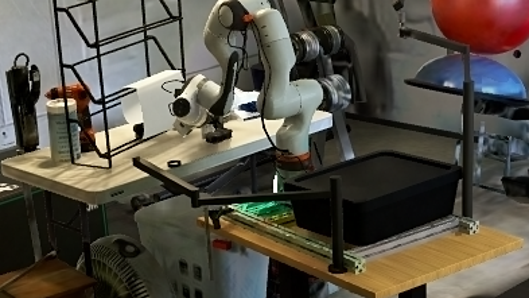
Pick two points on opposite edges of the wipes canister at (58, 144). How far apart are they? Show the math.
Actual span ≈ 17.8 cm
Endpoints: (55, 114), (61, 162)
Span in the image = √((61 - 55)² + (162 - 114)²) = 48 px
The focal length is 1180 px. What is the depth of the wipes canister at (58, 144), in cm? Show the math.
Distance = focal length × actual span / span in the image = 1180 × 17.8 / 48 = 437.6 cm
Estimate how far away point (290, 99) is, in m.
3.85
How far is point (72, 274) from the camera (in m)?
4.16
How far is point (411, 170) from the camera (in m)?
3.77
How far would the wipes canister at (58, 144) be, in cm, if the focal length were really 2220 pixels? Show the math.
Distance = focal length × actual span / span in the image = 2220 × 17.8 / 48 = 823.2 cm
